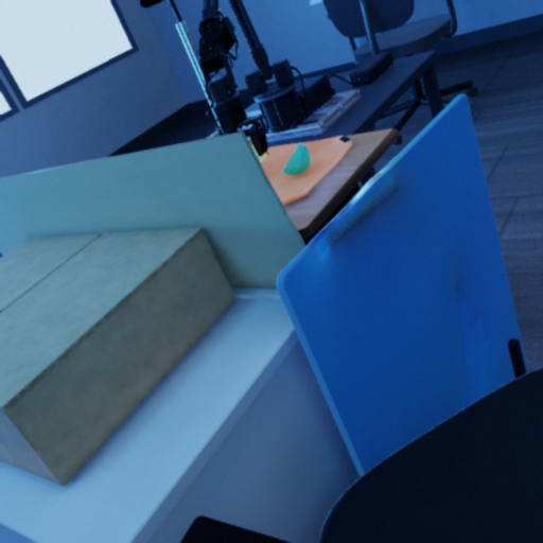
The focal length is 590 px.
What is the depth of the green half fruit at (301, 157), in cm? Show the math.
True span ≈ 4.9 cm
Edge pixels: (292, 174), (307, 149)
Span in pixels = sqrt((307 - 292)^2 + (174 - 149)^2) = 29 px
Depth = focal length * true span / span in pixels = 590 * 4.9 / 29 = 99.7 cm
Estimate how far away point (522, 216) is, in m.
2.10
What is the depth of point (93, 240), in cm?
104.1
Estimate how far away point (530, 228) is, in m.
2.02
